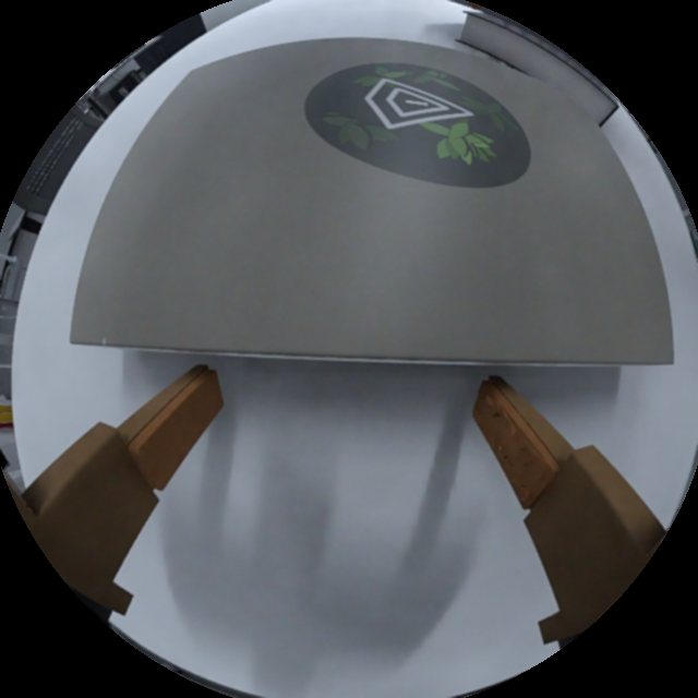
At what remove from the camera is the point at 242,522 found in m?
0.079

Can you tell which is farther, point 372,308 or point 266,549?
point 266,549

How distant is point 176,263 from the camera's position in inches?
1.92

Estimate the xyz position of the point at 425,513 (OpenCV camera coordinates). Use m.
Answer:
(0.029, 0.061, 0.078)

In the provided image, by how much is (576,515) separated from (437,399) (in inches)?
2.34

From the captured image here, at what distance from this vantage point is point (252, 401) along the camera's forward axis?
0.082 metres

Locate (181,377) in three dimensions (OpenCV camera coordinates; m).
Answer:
(-0.044, 0.008, 0.057)

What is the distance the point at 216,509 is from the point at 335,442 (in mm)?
61

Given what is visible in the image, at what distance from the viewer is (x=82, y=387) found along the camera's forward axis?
85 millimetres

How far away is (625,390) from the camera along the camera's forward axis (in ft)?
0.252

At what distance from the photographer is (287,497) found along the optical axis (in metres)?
0.080

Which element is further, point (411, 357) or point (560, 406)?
point (560, 406)

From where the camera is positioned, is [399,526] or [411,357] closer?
[411,357]

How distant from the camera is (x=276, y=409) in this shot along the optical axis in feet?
0.269

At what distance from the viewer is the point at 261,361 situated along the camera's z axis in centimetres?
8.3

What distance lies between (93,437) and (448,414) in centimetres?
9.6

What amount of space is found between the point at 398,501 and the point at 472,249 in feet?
0.272
